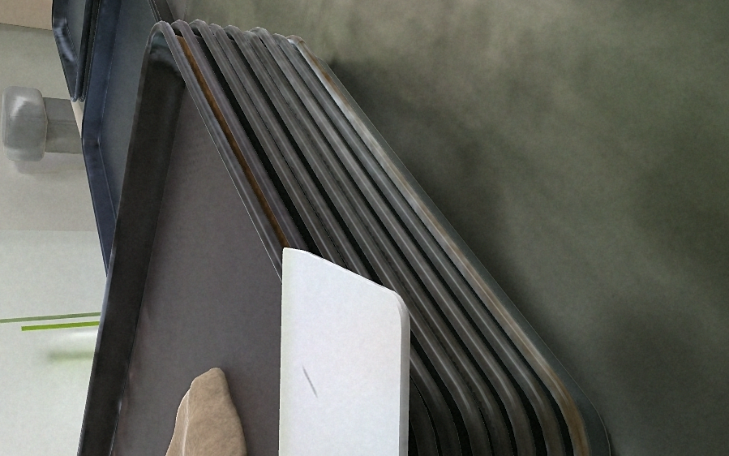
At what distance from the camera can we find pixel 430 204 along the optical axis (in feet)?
1.376

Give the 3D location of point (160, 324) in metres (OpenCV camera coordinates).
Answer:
(-0.156, 0.074, 0.592)

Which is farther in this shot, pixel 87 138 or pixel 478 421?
pixel 87 138

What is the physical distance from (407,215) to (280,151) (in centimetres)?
7.7

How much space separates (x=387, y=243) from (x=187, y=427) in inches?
6.97

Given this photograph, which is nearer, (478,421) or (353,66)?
(478,421)

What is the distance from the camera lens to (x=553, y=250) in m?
0.349

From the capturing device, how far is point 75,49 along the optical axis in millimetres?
1483

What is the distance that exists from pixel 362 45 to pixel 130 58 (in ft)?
2.271

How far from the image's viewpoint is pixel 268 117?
42.4 centimetres

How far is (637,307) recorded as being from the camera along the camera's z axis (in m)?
0.307

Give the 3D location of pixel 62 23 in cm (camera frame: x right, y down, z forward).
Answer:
(-61.5, -41.6, 157.9)

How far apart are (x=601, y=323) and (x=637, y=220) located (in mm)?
46

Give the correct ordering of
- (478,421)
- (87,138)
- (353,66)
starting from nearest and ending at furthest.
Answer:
(478,421) < (353,66) < (87,138)

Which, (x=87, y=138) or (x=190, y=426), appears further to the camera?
(x=87, y=138)

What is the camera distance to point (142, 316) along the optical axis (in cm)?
64.2

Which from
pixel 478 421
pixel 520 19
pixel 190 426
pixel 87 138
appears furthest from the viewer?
pixel 87 138

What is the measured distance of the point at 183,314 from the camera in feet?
1.762

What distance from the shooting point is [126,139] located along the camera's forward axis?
1122 mm

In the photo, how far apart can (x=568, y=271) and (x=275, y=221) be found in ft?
0.435

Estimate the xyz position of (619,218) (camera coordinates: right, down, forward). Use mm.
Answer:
(103, -4, 316)

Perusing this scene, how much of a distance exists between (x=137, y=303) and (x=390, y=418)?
46.1 cm

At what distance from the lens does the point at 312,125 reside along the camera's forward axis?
433 mm
